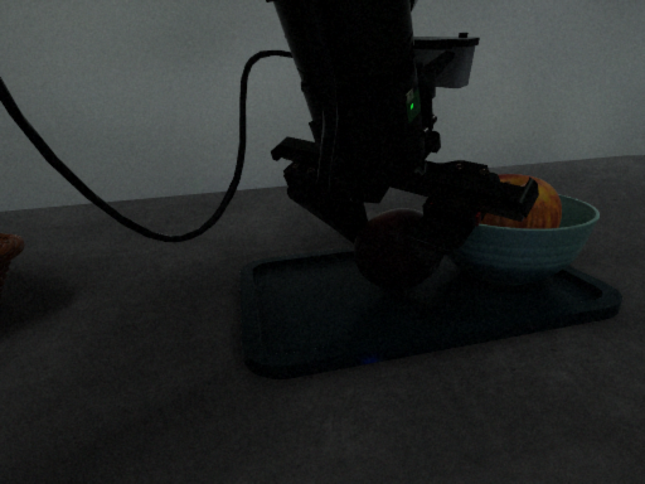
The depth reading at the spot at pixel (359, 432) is 18.1cm.
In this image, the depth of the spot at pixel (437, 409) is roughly 19.2cm.
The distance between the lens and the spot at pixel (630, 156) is 82.2cm.
